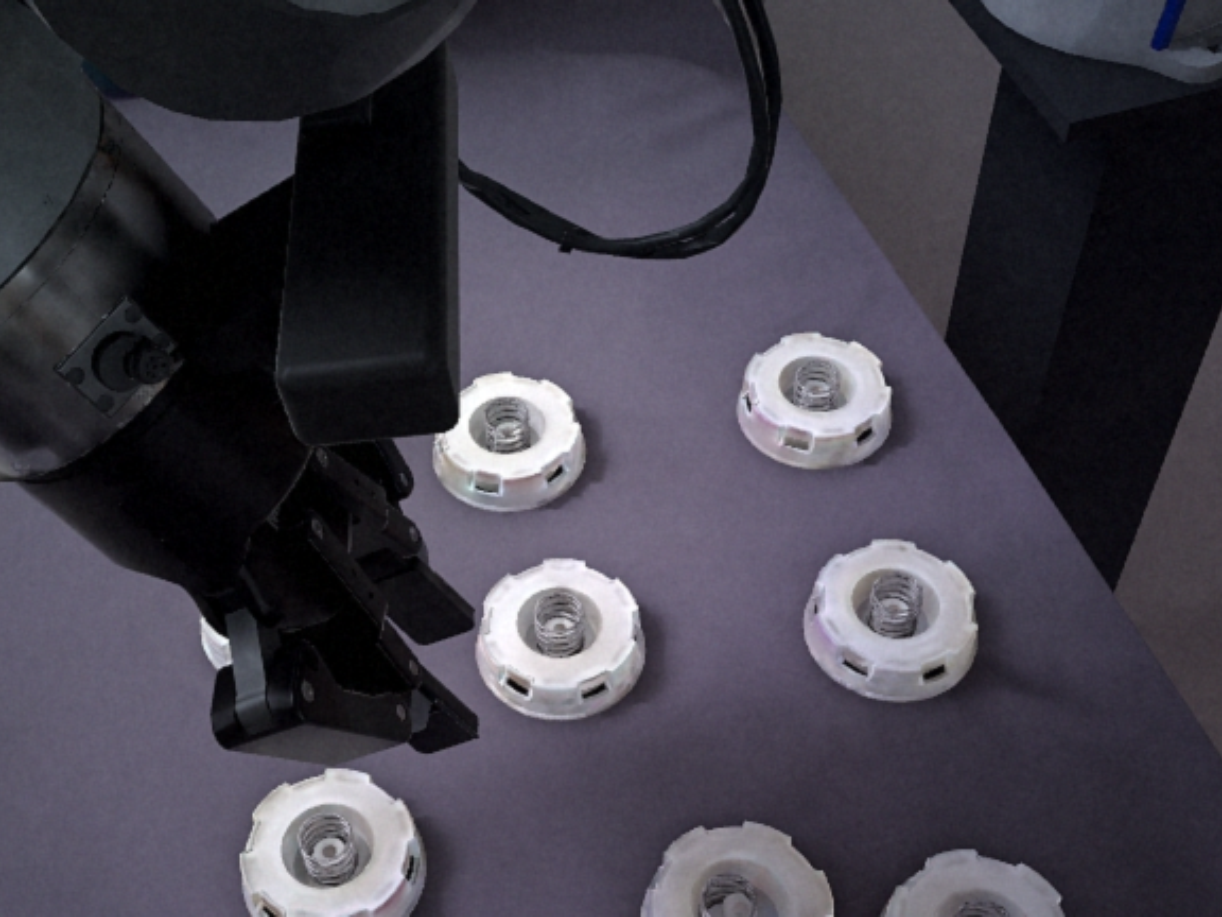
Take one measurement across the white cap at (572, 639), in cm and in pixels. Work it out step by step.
Real size ≈ 6.5 cm
Endpoints: (477, 639), (644, 639)
Apparent size = 644 − 477 = 167 px
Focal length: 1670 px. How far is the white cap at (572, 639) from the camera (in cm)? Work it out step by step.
Depth = focal length × real size / apparent size = 1670 × 6.5 / 167 = 65.0 cm
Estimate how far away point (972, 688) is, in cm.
62.9
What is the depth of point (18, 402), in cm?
36.6
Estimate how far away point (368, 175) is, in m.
0.39
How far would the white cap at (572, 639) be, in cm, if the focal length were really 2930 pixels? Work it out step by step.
Depth = focal length × real size / apparent size = 2930 × 6.5 / 167 = 114.0 cm
